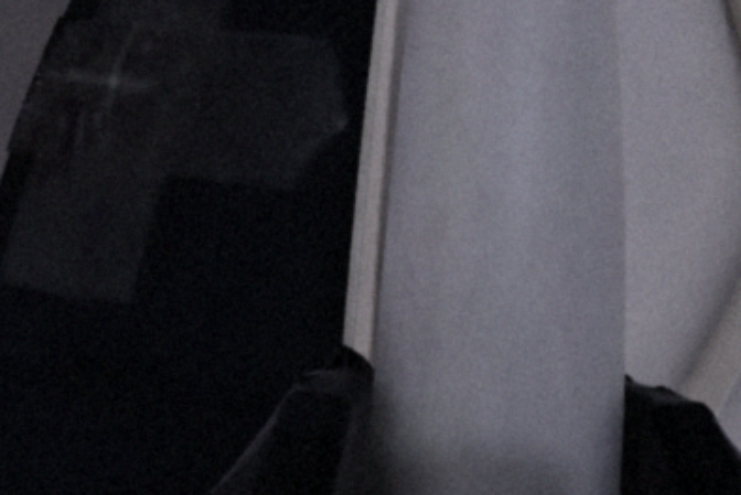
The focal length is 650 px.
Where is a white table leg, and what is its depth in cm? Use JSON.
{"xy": [508, 273], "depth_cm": 8.3}
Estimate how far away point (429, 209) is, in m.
0.089
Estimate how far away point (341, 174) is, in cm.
21.4
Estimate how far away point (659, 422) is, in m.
0.081
